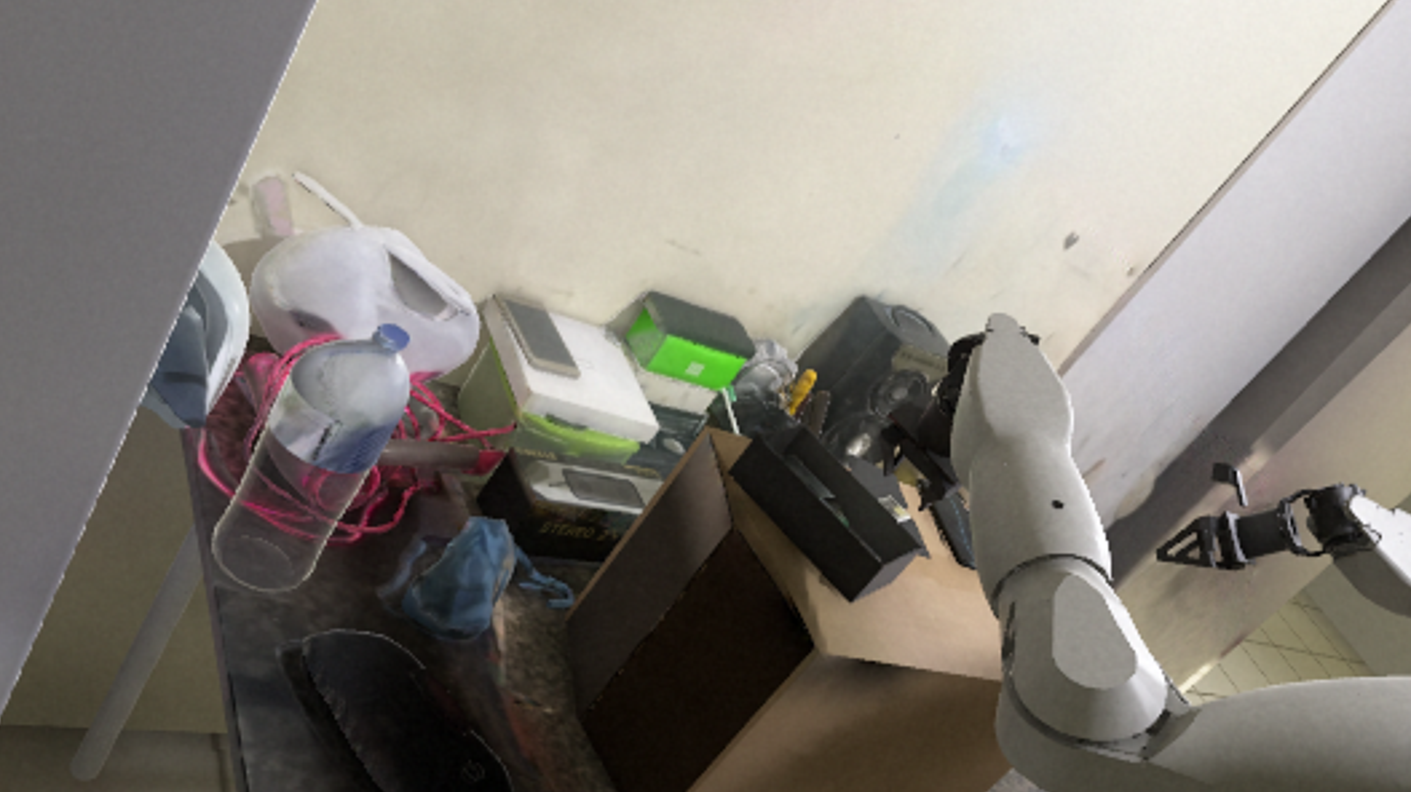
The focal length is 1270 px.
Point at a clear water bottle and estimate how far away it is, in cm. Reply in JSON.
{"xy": [287, 504], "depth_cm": 113.8}
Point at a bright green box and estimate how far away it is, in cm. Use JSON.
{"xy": [678, 357], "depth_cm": 168.6}
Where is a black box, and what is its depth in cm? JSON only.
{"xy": [868, 523], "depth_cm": 130.4}
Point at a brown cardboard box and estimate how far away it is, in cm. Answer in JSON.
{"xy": [756, 662], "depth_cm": 118.1}
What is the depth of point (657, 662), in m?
1.266
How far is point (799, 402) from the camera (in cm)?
181.1
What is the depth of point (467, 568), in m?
1.334
